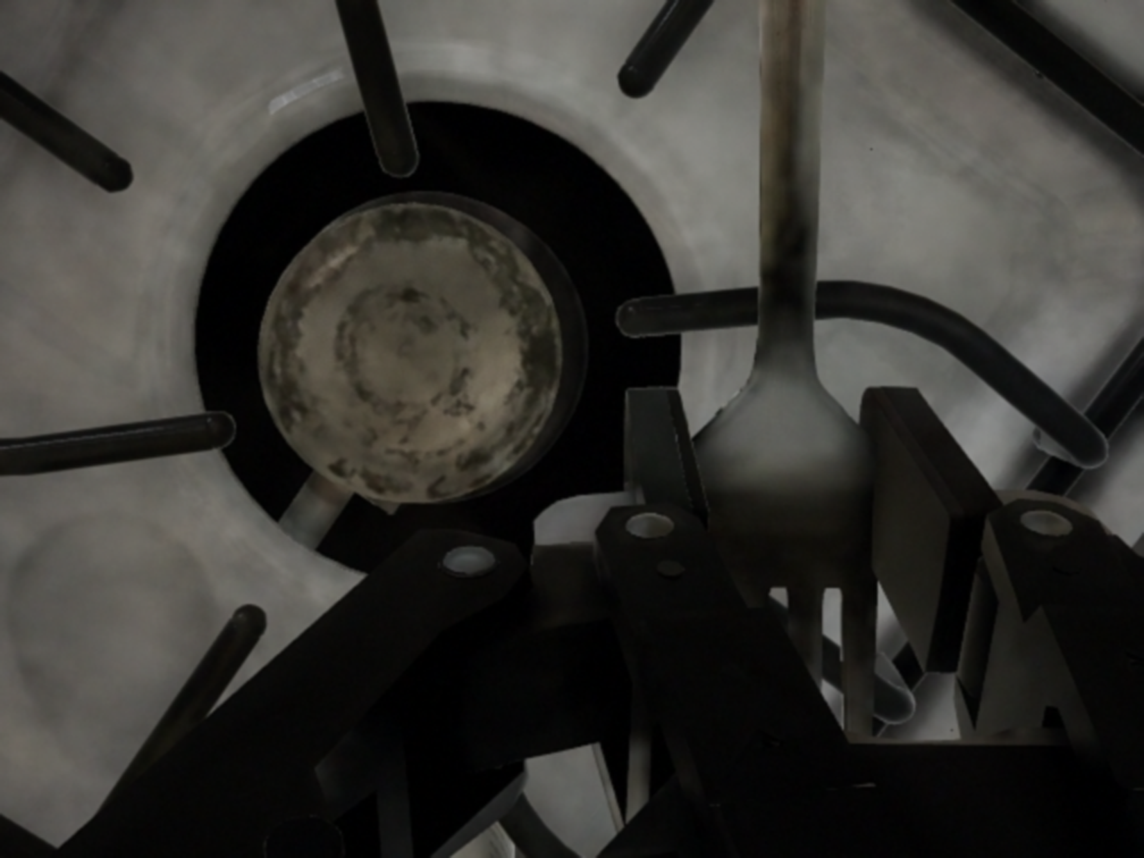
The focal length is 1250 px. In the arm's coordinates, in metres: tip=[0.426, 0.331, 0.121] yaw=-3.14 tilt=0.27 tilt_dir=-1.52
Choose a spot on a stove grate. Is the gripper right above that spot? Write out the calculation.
Stove grate: pixel (1078, 435)
Going straight down, the gripper lands at: (693, 374)
Error right in the image ~ 0.060 m
Error up in the image ~ -0.005 m
Image right, in the arm's axes = (cos(yaw), sin(yaw)) = (cos(-3.14), sin(-3.14)) = (-1.000, -0.002)
Image up, in the arm's axes = (-sin(yaw), cos(yaw)) = (0.002, -1.000)
Move = error right * image right + error up * image up = 0.060 * (-1.000, -0.002) + (-0.005) * (0.002, -1.000) = (-0.060, 0.005) m
New position = tip + move = (0.426, 0.331) + (-0.060, 0.005) = (0.366, 0.336) m
Distance to move = sqrt((-0.060)**2 + 0.005**2) = 0.060 m
Lined up (within 0.02 m)? 0.060 >= 0.02, so no
